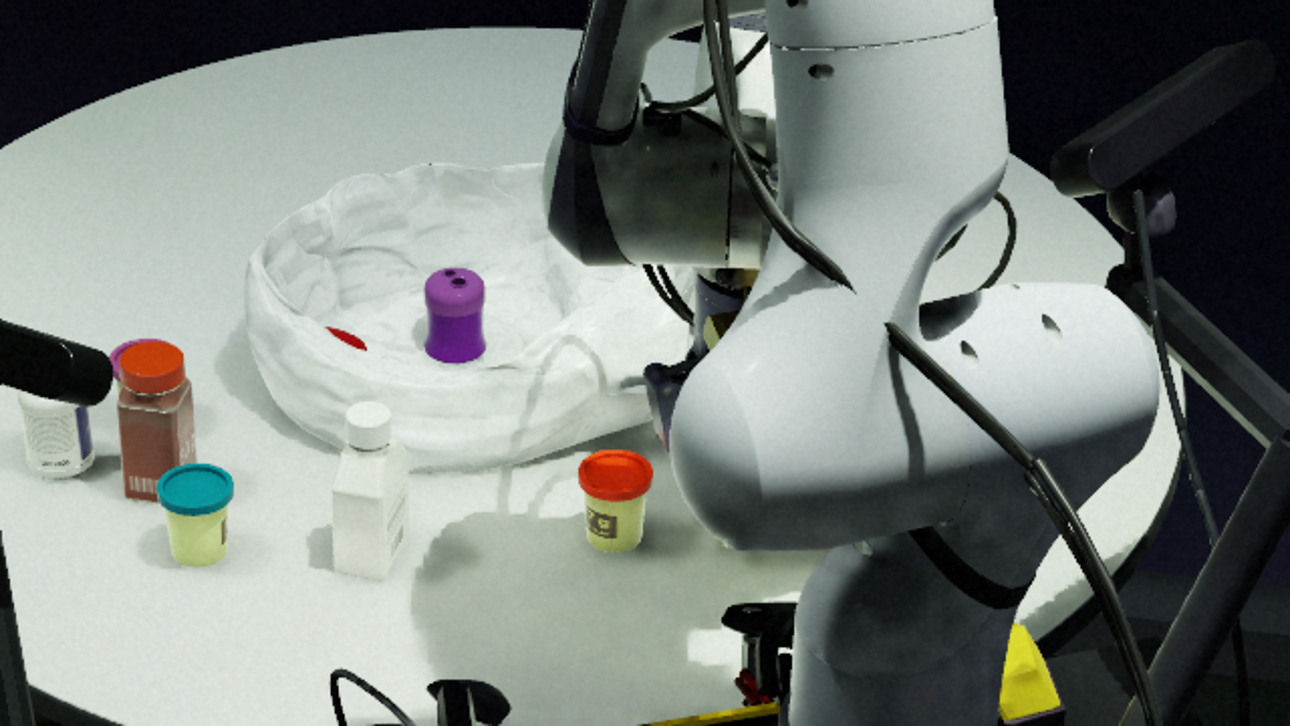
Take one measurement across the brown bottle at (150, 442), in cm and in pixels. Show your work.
Actual size ≈ 5.4 cm
Edges: (118, 445), (195, 438)
Size in the image = √((195 - 118)² + (445 - 438)²) = 77 px
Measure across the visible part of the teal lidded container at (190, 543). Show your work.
Actual size ≈ 3.9 cm
Edges: (169, 539), (227, 535)
Size in the image = √((227 - 169)² + (539 - 535)²) = 58 px
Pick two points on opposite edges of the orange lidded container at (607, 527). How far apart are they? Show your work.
Actual size ≈ 3.8 cm
Edges: (587, 522), (642, 522)
Size in the image = 642 - 587 = 55 px
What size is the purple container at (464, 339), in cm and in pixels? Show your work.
Actual size ≈ 6.9 cm
Edges: (455, 268), (455, 362)
Size in the image = 362 - 268 = 94 px
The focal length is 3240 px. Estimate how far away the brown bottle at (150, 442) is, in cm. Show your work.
Distance = focal length × actual size / size in the image = 3240 × 5.4 / 77 = 227.2 cm
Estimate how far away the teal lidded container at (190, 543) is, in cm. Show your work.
Distance = focal length × actual size / size in the image = 3240 × 3.9 / 58 = 217.9 cm
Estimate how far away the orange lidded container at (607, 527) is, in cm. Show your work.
Distance = focal length × actual size / size in the image = 3240 × 3.8 / 55 = 223.9 cm
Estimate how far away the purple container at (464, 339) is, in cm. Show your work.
Distance = focal length × actual size / size in the image = 3240 × 6.9 / 94 = 237.8 cm
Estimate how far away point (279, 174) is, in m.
2.603
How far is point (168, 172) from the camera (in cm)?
260.2
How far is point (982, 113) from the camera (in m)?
1.538
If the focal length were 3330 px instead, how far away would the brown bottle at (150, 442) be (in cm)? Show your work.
Distance = focal length × actual size / size in the image = 3330 × 5.4 / 77 = 233.5 cm
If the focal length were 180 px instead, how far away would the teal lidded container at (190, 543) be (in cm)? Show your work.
Distance = focal length × actual size / size in the image = 180 × 3.9 / 58 = 12.1 cm
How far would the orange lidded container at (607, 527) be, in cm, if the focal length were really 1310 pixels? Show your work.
Distance = focal length × actual size / size in the image = 1310 × 3.8 / 55 = 90.5 cm
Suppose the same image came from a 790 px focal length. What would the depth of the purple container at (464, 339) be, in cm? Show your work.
Distance = focal length × actual size / size in the image = 790 × 6.9 / 94 = 58.0 cm
